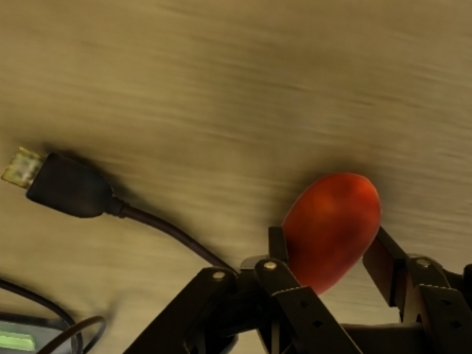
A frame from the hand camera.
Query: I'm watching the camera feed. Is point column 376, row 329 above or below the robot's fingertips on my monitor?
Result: below
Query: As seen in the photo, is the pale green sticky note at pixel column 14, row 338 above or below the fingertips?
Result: below
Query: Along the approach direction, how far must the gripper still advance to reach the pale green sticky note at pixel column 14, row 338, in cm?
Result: approx. 6.8 cm
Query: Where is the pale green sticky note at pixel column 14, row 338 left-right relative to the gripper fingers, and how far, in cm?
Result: 22.1 cm left
